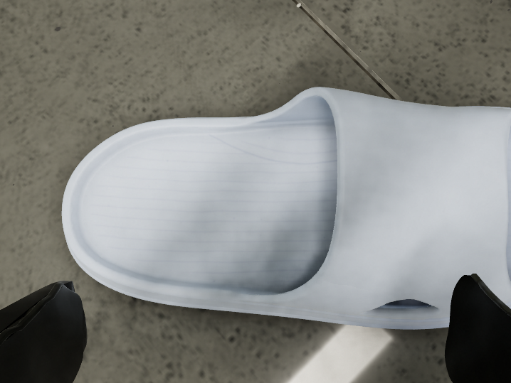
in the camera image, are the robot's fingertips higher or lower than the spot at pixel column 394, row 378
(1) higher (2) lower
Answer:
1
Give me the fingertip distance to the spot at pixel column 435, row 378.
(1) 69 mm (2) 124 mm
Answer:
2
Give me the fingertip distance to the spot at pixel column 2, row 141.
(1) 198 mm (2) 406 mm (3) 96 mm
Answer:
1
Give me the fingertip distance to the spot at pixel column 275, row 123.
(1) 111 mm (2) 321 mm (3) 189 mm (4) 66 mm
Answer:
1
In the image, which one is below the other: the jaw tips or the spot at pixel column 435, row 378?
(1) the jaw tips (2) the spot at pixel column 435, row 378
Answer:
2
